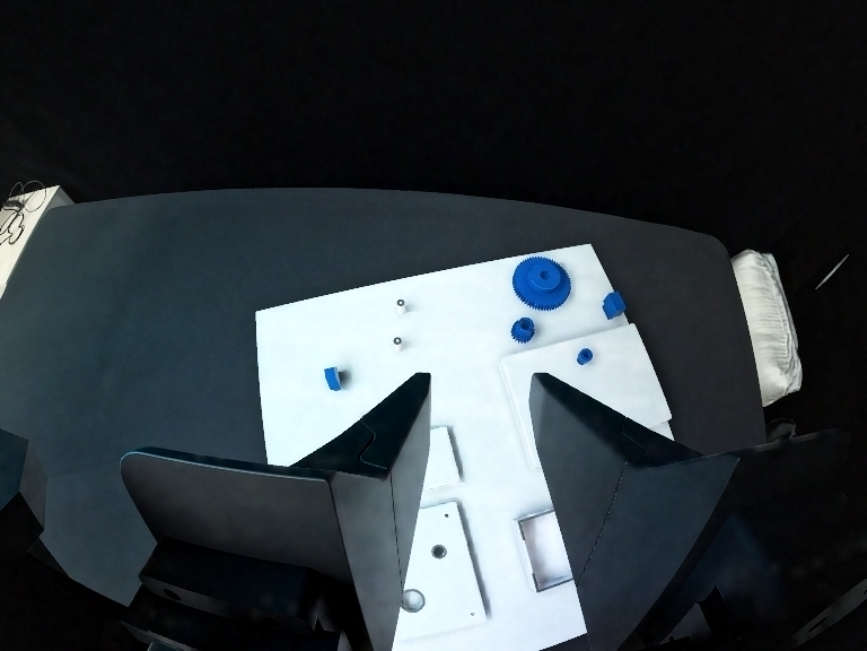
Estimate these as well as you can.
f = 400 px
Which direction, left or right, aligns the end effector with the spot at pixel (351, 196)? left
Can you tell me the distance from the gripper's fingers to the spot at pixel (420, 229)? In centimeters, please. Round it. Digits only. 36
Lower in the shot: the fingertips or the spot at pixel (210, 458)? the spot at pixel (210, 458)
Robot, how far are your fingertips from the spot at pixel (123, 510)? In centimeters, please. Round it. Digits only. 43
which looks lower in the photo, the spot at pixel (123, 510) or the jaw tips the spot at pixel (123, 510)
